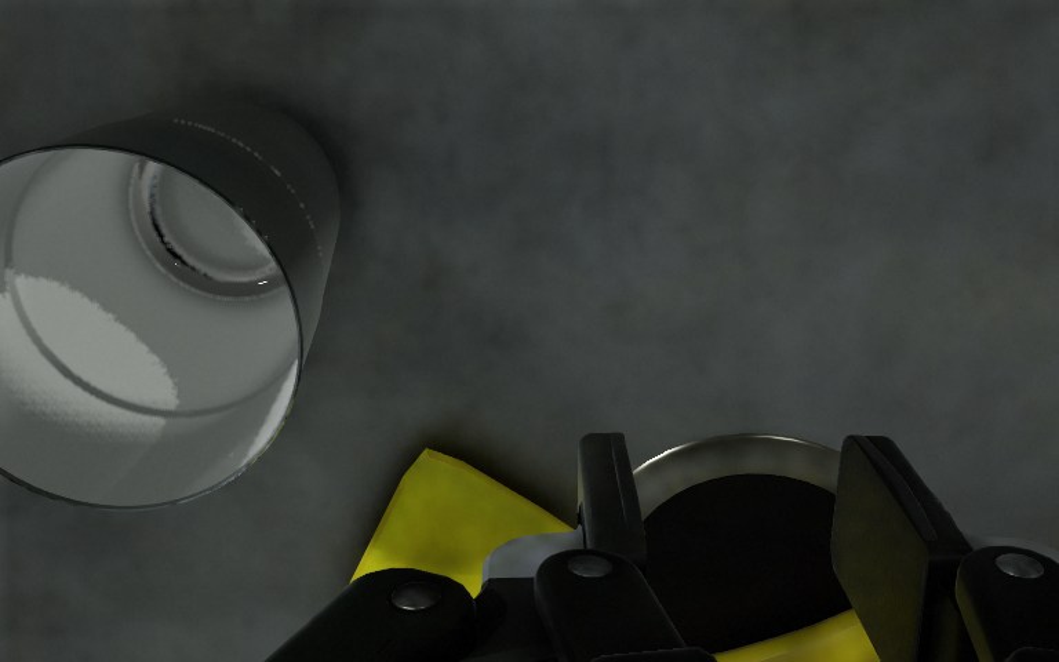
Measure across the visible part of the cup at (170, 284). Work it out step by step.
True size ~ 7.8 cm
Edges: (170, 106), (170, 506)
Size in pixels = 506 - 106 = 400 px
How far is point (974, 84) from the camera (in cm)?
28.0
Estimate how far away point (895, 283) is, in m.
0.297
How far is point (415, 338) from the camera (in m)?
0.301
